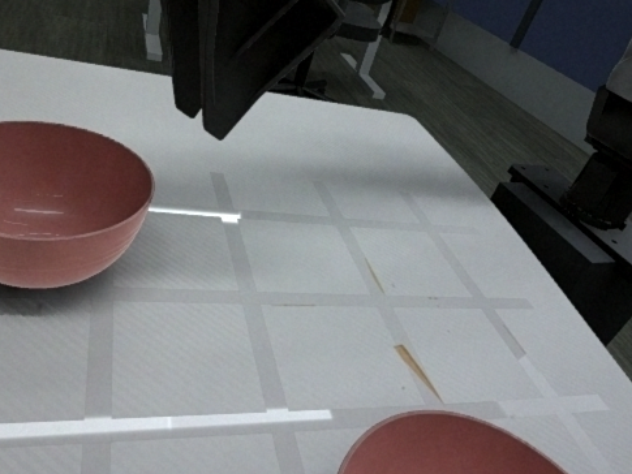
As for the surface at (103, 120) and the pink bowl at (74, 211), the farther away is the surface at (103, 120).
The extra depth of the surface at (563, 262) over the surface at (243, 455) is 297 mm.
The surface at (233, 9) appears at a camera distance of 226 mm.
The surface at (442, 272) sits 426 mm from the camera.
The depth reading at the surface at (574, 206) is 581 mm.
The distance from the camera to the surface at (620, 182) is 549 mm.
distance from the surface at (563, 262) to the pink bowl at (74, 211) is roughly 451 mm
